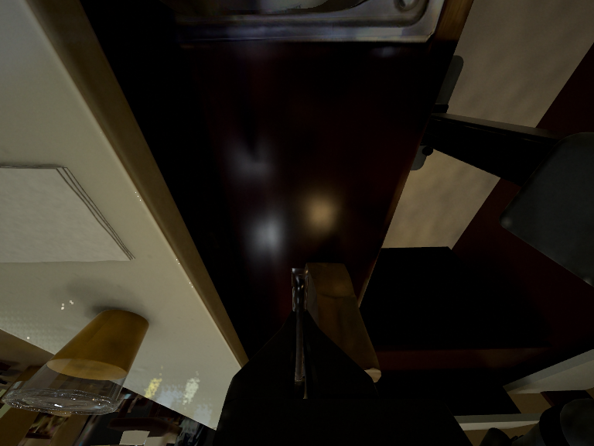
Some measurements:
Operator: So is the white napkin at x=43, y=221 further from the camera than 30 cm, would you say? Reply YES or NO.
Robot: NO
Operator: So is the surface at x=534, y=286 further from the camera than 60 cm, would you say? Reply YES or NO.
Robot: YES
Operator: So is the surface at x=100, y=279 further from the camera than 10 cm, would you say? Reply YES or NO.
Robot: YES
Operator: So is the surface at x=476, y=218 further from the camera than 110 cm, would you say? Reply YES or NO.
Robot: YES
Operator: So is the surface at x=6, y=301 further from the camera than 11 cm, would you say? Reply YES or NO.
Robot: YES
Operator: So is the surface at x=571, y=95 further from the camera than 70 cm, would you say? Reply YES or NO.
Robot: YES
